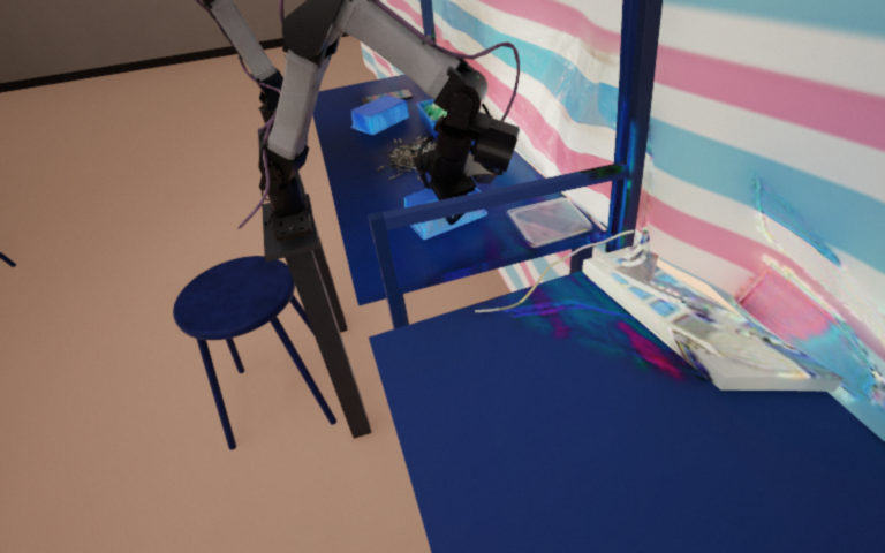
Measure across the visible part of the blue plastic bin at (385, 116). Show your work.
Physical size ≈ 16.9 cm
Edge pixels: (351, 127), (406, 103)
Apparent size = sqrt((406 - 351)^2 + (127 - 103)^2) = 60 px
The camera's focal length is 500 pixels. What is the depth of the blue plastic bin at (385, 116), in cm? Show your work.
Distance = focal length * physical size / apparent size = 500 * 16.9 / 60 = 140.8 cm
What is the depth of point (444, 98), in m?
0.747
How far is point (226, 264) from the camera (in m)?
1.432
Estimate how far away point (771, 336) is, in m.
0.658
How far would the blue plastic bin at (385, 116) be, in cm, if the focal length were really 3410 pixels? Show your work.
Distance = focal length * physical size / apparent size = 3410 * 16.9 / 60 = 960.5 cm
